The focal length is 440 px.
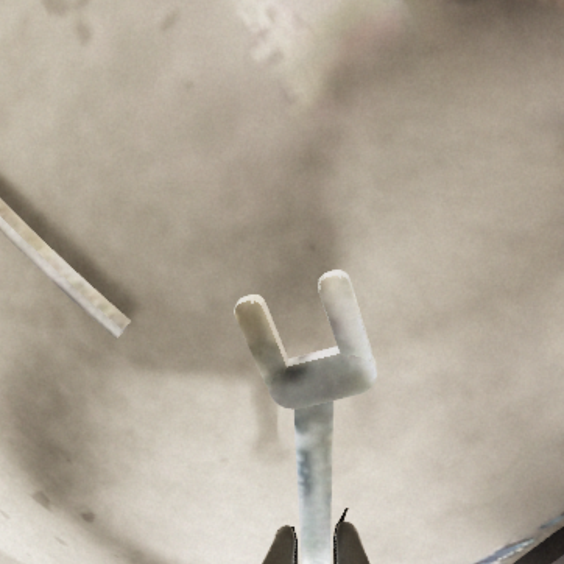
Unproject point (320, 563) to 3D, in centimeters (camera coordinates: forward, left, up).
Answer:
(9.1, -0.8, -6.9)

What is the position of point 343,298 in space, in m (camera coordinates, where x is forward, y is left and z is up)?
(0.065, -0.009, -0.002)

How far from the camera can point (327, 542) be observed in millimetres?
88

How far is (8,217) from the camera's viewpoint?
0.118 m

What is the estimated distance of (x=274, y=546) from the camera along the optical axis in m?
0.080

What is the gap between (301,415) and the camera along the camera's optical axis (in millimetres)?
74

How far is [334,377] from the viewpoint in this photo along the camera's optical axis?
70 millimetres

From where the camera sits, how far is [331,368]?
70 millimetres

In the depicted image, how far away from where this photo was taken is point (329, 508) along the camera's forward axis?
0.083m

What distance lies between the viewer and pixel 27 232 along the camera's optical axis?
120 millimetres
